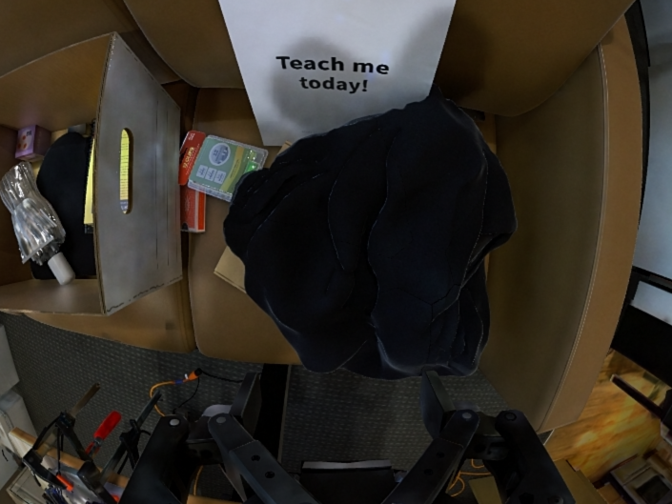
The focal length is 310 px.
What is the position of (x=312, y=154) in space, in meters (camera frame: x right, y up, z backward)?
(-0.029, 0.120, -0.368)

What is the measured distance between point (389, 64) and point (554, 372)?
0.465 m

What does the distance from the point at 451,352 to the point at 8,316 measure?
1966 millimetres

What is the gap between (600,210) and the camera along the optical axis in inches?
11.25

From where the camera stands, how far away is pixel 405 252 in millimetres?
308

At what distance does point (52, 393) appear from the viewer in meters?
1.041

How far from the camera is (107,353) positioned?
1006mm

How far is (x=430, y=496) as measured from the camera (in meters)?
0.067

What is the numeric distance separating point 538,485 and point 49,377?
1.923 m

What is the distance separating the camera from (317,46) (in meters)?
0.275

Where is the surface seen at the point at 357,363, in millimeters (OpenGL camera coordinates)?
(37, -185, -489)

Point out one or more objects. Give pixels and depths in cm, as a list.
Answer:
- black shirt (361, 215): 32.9 cm
- green blister pack (199, 164): 45.1 cm
- clear crinkled cylinder (40, 237): 34.4 cm

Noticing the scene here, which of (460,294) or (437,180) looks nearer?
(437,180)

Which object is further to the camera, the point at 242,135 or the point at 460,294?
the point at 242,135

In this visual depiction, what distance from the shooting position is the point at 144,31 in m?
0.253

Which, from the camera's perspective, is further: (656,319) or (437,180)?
(656,319)

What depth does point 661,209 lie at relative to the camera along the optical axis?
881 mm

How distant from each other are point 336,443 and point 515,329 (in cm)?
102.7
